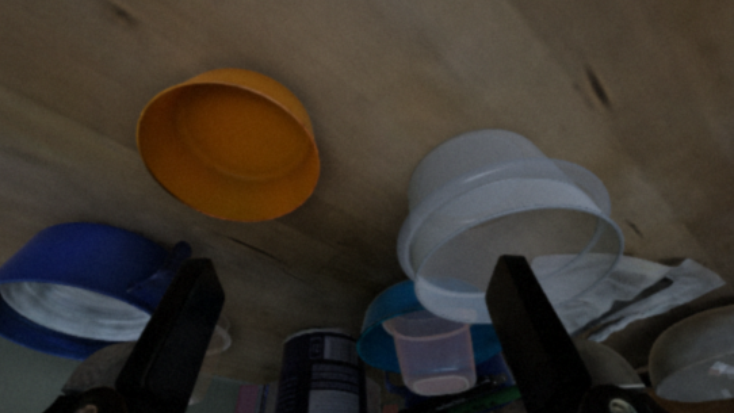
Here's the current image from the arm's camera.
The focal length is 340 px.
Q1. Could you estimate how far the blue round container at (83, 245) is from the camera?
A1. about 18.7 centimeters

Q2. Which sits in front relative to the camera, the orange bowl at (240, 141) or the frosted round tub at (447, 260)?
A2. the orange bowl

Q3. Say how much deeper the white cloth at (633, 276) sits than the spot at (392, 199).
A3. about 5.1 centimeters

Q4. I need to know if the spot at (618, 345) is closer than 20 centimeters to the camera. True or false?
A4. false

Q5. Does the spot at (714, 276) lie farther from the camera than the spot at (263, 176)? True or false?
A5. true

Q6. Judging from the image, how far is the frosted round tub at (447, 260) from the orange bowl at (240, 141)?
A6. about 13.4 centimeters

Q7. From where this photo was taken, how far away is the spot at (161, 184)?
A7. about 15.3 centimeters

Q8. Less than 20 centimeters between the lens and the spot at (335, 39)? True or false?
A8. true

